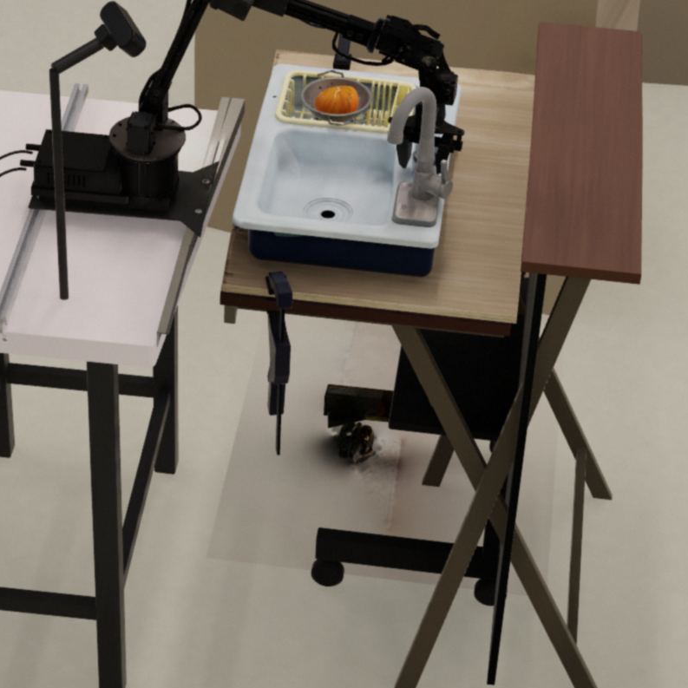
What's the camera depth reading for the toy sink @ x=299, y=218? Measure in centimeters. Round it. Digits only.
286

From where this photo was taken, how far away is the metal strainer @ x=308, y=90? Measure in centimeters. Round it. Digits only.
308

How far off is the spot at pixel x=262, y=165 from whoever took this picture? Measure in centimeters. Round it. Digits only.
295

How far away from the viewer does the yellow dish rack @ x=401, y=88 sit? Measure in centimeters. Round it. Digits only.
311

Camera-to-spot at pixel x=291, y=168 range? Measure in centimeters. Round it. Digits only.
304

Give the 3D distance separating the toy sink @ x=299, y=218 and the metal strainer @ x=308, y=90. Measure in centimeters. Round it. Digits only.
29

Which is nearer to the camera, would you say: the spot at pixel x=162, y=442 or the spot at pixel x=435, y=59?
spot at pixel x=435, y=59

